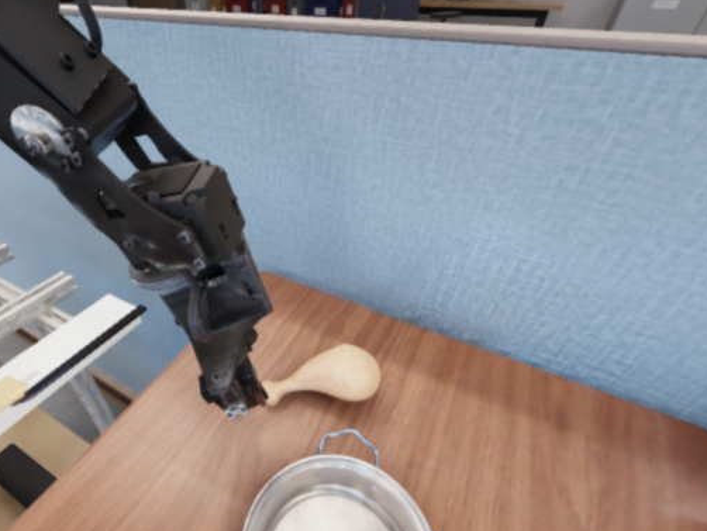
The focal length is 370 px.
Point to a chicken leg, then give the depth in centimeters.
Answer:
(345, 375), 26.1 centimeters

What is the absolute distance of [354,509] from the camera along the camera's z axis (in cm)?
21.6

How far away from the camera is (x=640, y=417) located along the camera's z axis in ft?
1.024

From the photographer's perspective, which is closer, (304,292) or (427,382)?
(427,382)

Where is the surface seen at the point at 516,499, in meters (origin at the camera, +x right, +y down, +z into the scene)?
(0.096, 0.149, 0.242)

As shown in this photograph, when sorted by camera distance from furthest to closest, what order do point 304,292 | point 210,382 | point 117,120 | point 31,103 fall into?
point 304,292
point 210,382
point 117,120
point 31,103

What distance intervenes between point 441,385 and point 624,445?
123mm

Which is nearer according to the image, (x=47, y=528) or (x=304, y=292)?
(x=47, y=528)

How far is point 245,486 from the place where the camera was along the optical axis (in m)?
0.215

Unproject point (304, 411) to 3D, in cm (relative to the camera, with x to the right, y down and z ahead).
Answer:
(-4.0, 11.1, 26.6)

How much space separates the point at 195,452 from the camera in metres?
0.225

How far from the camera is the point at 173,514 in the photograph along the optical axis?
193 mm

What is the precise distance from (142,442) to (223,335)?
128mm

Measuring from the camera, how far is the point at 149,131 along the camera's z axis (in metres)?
0.142

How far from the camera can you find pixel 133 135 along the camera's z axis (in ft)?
0.469

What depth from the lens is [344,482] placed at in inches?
8.70

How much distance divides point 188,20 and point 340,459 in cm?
35.9

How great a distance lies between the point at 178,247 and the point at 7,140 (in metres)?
0.063
